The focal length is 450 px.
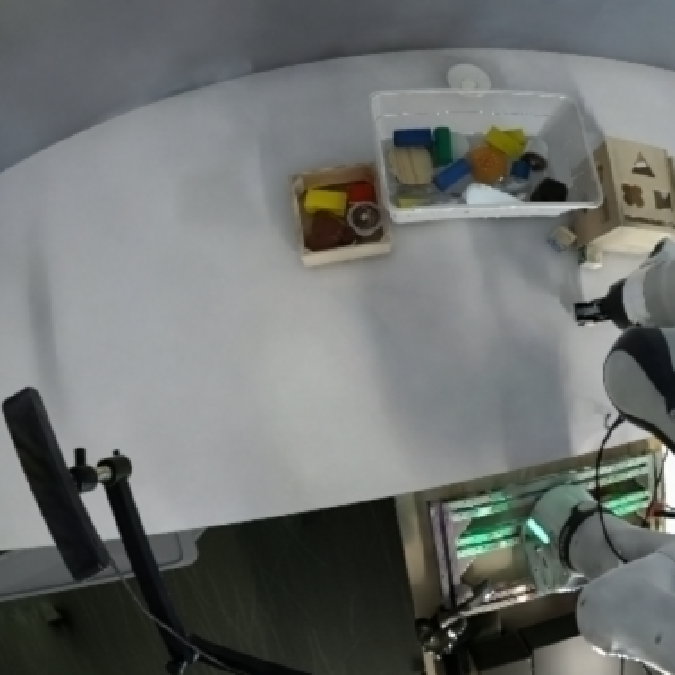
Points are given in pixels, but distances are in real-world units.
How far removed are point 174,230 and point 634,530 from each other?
84.4 centimetres

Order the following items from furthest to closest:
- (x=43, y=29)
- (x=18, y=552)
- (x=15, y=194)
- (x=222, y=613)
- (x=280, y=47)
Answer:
1. (x=222, y=613)
2. (x=18, y=552)
3. (x=15, y=194)
4. (x=280, y=47)
5. (x=43, y=29)

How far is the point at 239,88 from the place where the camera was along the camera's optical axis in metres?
0.732

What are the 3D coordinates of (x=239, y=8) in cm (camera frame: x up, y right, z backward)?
(50.2, -15.3, -55.6)

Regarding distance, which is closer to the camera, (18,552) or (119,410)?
(119,410)

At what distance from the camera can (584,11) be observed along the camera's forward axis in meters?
0.583

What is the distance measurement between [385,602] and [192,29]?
1971 millimetres

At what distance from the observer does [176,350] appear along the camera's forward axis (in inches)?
27.56

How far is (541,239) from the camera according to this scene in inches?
27.21

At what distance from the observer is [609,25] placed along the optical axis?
61.0 cm

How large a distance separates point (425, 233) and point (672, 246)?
0.369 metres

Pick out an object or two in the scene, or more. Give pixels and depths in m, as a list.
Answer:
- wooden shape sorter cube [634, 233]: 0.571 m
- clear plastic tote [462, 104]: 0.630 m

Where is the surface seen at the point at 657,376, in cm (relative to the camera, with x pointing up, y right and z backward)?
(-2.3, 28.2, -33.1)

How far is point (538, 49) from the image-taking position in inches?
28.12

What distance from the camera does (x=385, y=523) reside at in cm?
169.1

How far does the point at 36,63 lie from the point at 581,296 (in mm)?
953

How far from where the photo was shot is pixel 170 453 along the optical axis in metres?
0.688

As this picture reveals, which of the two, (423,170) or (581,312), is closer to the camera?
(581,312)
